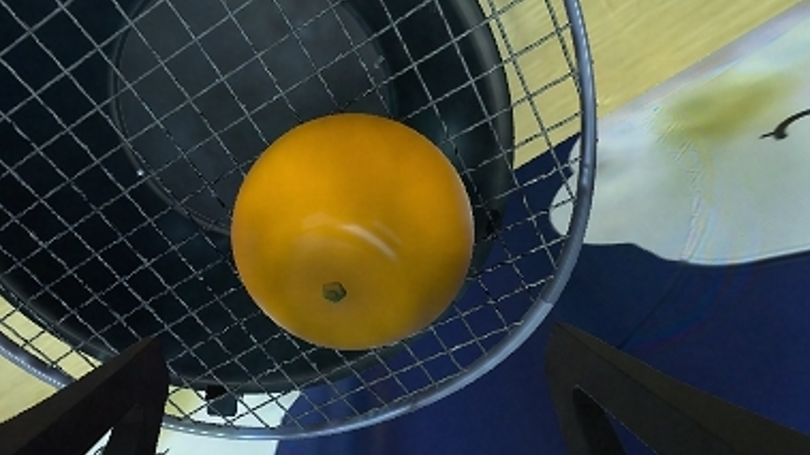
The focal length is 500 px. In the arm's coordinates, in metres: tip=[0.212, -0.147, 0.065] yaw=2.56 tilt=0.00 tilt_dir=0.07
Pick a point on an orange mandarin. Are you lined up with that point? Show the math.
Orange mandarin: at (360, 225)
Where the gripper would land: (356, 294)
Error right in the picture ≈ 0.002 m
Error up in the picture ≈ 0.021 m
Picture right, in the arm's axes = (cos(yaw), sin(yaw)) = (cos(2.56), sin(2.56)) = (-0.836, 0.549)
Picture up, in the arm's axes = (-sin(yaw), cos(yaw)) = (-0.549, -0.836)
Move = error right · picture right + error up · picture up = 0.002 · (-0.836, 0.549) + 0.021 · (-0.549, -0.836) = (-0.013, -0.016) m
Target = tip + move = (0.212, -0.147) + (-0.013, -0.016) = (0.199, -0.163) m
Length of the move = √((-0.013)² + (-0.016)²) = 0.021 m
Lined up (within 0.02 m)? 0.021 ≥ 0.02, so no
